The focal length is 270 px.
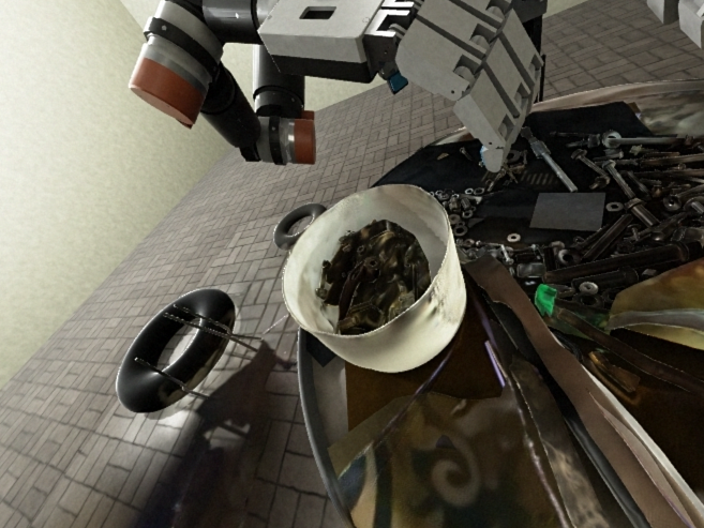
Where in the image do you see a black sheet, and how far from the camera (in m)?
(519, 196), 0.319 m

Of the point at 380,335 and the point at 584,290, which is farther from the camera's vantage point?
the point at 584,290

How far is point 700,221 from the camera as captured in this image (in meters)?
0.201

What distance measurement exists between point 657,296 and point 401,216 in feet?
0.680

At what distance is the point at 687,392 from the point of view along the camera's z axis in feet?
0.490

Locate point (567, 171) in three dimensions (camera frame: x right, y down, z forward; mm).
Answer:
(260, -108, 310)

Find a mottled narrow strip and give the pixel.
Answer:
[564,463]

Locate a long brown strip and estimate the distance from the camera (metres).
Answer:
(634, 474), 0.120 metres

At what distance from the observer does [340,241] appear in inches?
11.10

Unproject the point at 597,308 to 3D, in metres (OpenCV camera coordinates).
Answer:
(0.191, 0.036, 0.194)

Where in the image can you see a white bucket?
[421,333]

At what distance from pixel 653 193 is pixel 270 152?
585 mm

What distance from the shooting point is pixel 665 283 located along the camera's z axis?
183mm

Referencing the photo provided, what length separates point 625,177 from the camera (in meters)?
0.273

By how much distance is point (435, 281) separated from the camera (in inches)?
6.48

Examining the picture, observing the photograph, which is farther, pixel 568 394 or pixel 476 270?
pixel 476 270

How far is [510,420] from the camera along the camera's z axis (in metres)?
0.177

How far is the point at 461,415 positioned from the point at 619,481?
0.088m

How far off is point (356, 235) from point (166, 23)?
1.025ft

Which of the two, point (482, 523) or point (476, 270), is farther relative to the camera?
point (476, 270)

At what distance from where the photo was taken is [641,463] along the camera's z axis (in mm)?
119
